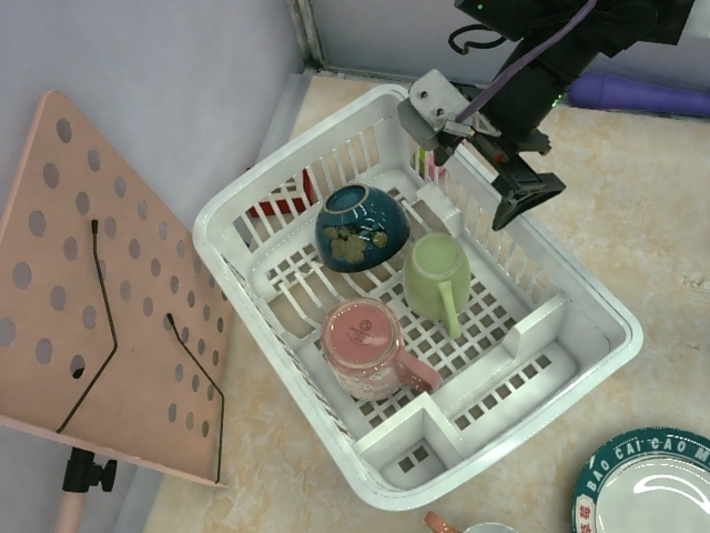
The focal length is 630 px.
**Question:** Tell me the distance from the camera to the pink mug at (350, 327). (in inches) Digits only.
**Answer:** 26.6

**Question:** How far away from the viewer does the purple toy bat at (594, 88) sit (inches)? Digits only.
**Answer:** 36.2

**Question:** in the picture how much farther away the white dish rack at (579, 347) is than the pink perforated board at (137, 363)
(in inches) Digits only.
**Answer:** 4.3

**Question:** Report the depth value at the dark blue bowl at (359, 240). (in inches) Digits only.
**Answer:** 29.5

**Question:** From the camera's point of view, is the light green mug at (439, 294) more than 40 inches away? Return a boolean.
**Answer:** false

